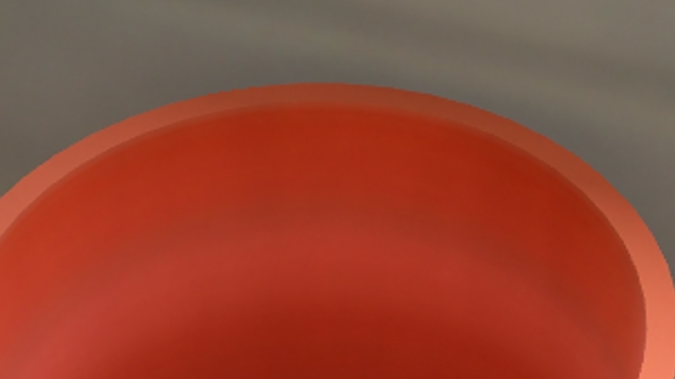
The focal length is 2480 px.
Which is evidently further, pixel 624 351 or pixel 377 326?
pixel 377 326

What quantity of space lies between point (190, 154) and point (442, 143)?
4.1cm

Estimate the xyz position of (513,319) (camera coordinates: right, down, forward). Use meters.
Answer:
(0.029, 0.022, 0.413)

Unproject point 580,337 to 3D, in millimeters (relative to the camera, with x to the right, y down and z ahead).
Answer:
(39, 24, 398)

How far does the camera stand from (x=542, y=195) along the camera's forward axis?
1.286 ft

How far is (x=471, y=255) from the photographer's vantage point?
16.19 inches

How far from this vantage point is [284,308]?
428 millimetres

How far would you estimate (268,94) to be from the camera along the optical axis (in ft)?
1.32

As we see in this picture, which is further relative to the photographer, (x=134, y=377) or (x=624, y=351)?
(x=134, y=377)

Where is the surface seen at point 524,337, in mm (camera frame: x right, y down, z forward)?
(31, 25, 413)

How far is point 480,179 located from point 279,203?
36mm

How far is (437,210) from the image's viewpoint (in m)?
0.41

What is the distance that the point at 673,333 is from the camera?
1.173 feet

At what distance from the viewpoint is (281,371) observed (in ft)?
1.43

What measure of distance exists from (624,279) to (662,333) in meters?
0.02

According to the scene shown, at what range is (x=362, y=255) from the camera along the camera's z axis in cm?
42.0

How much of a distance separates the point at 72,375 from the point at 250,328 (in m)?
0.04

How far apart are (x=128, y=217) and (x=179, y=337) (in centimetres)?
3.0

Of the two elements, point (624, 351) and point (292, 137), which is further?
point (292, 137)

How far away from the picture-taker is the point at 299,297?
0.43m

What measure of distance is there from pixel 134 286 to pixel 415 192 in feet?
0.16
